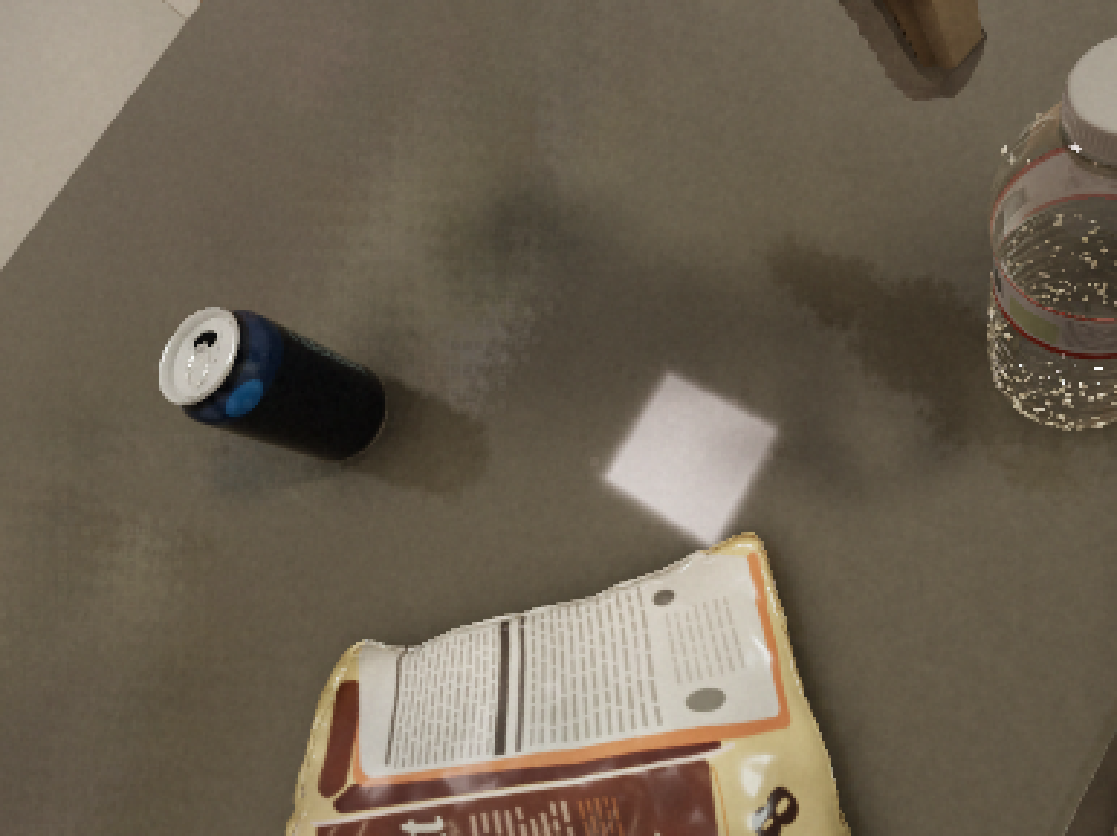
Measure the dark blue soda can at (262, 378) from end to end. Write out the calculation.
Physical size ≈ 12.8 cm
Edge pixels: (165, 348), (387, 417)
Apparent size = √((387 - 165)² + (417 - 348)²) = 232 px
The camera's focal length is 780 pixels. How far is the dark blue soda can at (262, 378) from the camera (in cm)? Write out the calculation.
Distance from the camera = focal length × physical size / apparent size = 780 × 12.8 / 232 = 43.0 cm
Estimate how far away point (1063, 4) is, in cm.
41.4
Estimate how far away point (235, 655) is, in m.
0.48
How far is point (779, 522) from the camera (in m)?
0.38
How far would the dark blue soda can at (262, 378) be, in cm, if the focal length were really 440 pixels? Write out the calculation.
Distance from the camera = focal length × physical size / apparent size = 440 × 12.8 / 232 = 24.3 cm
